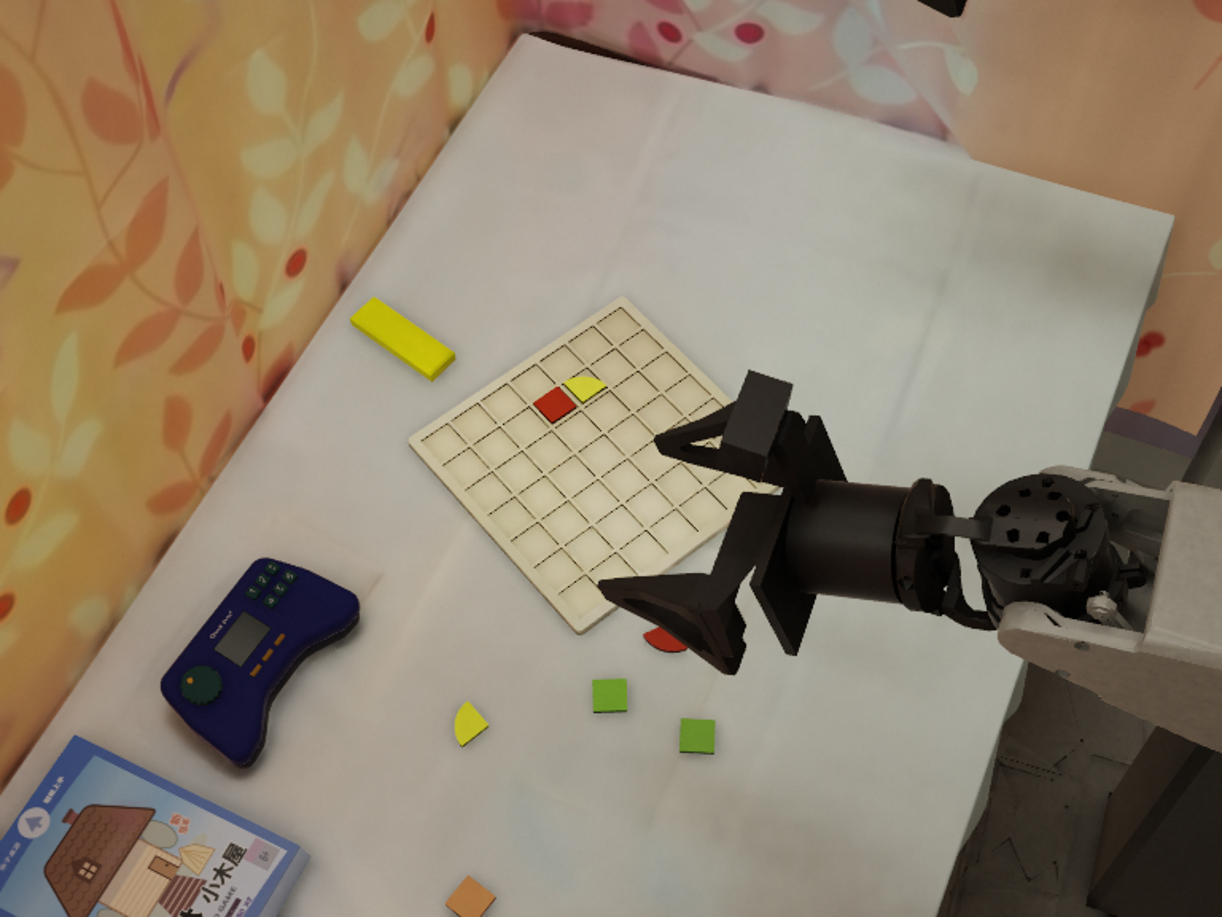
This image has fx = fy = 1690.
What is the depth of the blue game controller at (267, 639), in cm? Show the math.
True size ≈ 14.3 cm
Endpoints: (197, 735), (316, 574)
Size in the image = √((316 - 197)² + (735 - 574)²) = 200 px
Distance = focal length · true size / size in the image = 1690 · 14.3 / 200 = 120.8 cm
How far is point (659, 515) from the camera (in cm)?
130.0
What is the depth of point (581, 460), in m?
1.32
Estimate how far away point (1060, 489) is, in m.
0.78
